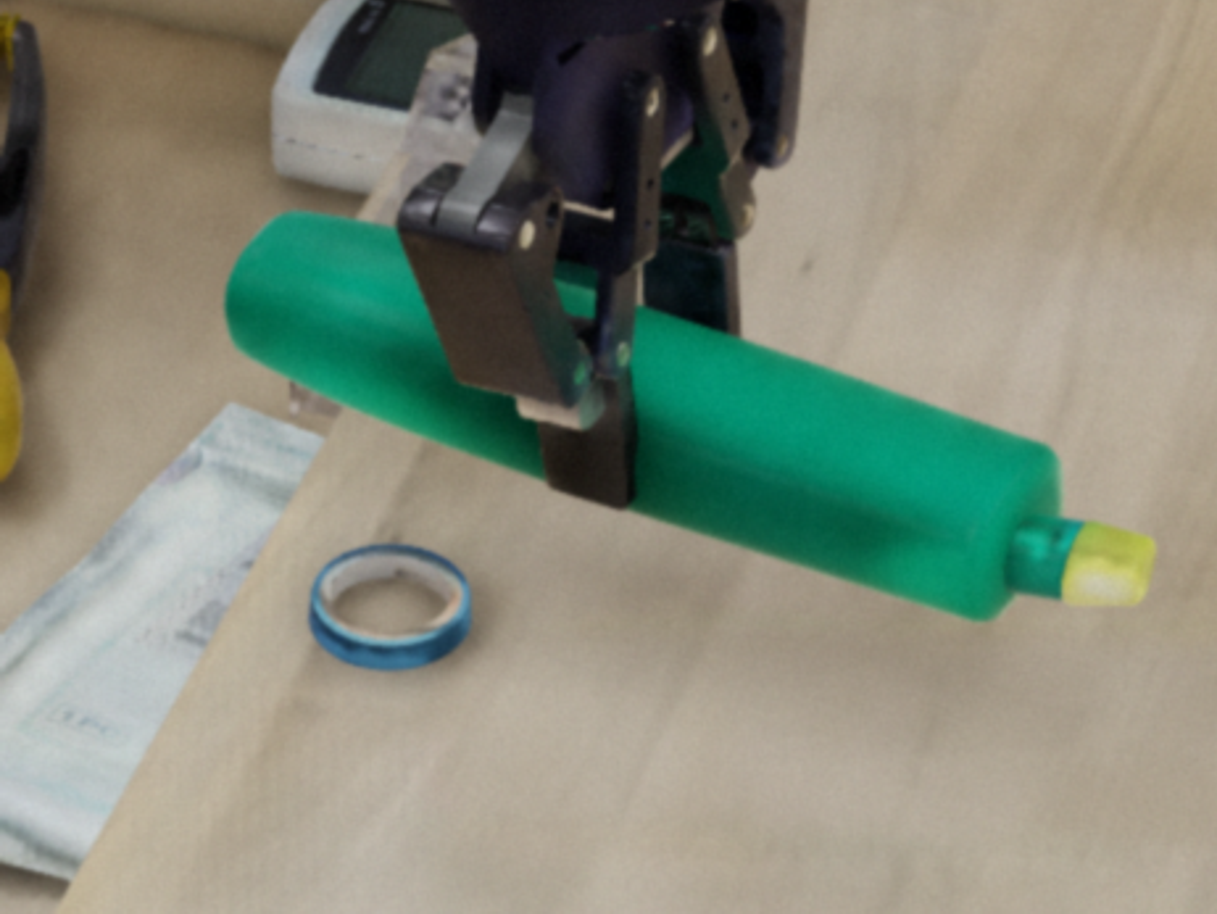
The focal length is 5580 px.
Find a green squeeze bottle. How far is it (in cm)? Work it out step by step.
Location: (857, 496)
Opposite edges: (810, 571), (871, 382)
Size in the image = √((871 − 810)² + (571 − 382)²) = 199 px
Physical size ≈ 4.5 cm
Depth = focal length × physical size ÷ size in the image = 5580 × 4.5 ÷ 199 = 126.2 cm
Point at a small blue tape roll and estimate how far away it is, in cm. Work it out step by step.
Location: (388, 657)
Opposite edges: (308, 608), (471, 608)
Size in the image = 471 − 308 = 163 px
Physical size ≈ 3.7 cm
Depth = focal length × physical size ÷ size in the image = 5580 × 3.7 ÷ 163 = 126.7 cm
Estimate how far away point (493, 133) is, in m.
1.145
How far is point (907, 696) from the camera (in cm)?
127.4
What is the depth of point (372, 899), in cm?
121.5
